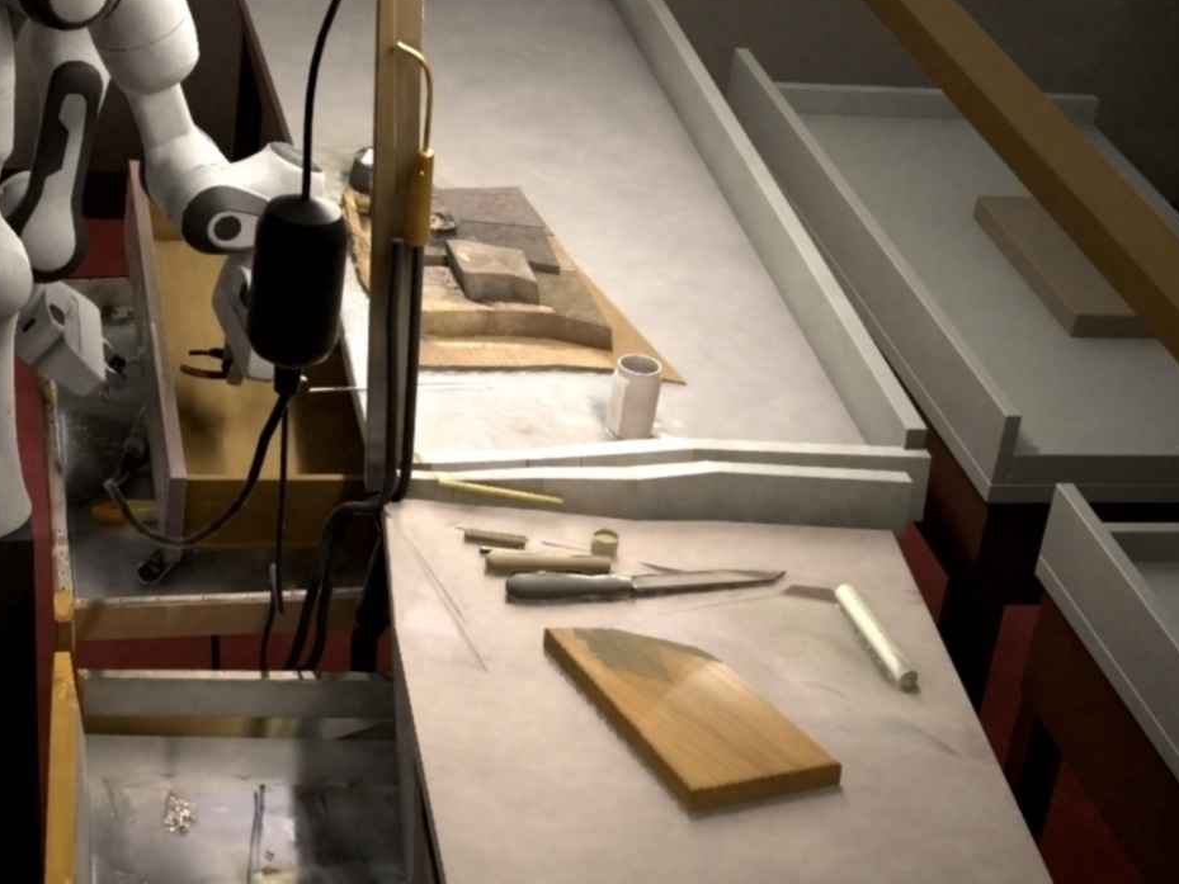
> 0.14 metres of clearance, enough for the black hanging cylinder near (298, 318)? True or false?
True.
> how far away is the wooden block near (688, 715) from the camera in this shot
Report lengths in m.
2.75 metres.
